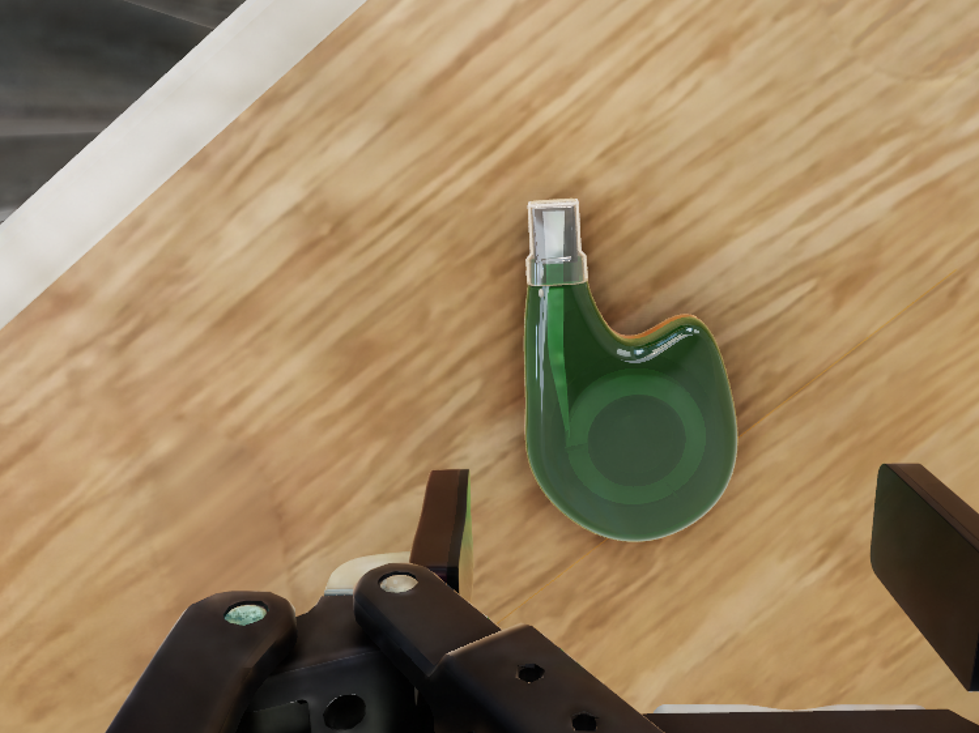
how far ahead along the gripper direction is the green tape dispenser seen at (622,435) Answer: 0.037 meters from the fingertips.
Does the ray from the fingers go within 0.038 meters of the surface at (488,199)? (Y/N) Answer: N
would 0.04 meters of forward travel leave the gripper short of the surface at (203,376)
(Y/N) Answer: Y
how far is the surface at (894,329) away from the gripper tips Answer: Something like 0.088 meters.
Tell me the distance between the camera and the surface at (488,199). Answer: Its depth is about 0.208 meters.
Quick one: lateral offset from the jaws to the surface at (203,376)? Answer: From here, 0.105 meters to the left.
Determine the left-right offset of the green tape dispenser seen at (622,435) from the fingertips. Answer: That's 0.003 meters to the left.
